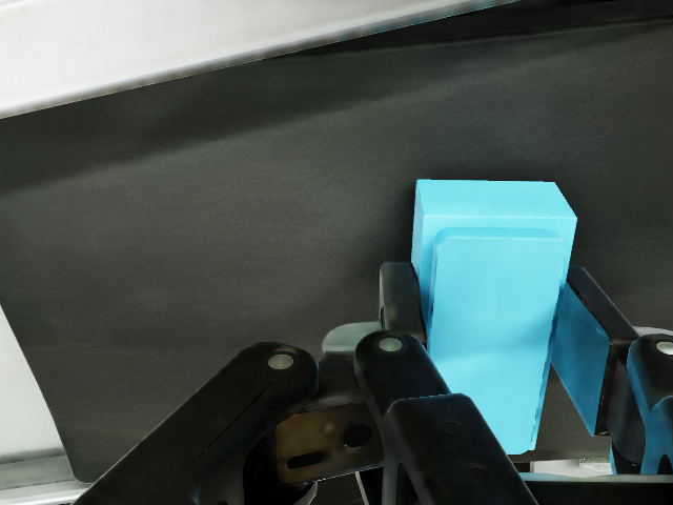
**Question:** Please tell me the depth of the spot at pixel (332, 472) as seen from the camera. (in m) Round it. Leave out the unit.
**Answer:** 0.12

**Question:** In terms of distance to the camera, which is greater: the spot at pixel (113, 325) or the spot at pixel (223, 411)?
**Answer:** spot at pixel (113, 325)

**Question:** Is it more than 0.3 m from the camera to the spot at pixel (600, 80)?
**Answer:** No

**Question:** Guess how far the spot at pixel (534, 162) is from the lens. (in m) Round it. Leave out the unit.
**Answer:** 0.16

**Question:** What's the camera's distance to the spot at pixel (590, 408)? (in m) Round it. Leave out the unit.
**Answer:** 0.14

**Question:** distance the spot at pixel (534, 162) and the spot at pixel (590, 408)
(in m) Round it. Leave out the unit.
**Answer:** 0.06

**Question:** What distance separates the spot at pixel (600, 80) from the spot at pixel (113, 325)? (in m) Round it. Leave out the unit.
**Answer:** 0.13

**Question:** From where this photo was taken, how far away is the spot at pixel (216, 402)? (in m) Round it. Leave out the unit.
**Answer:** 0.10

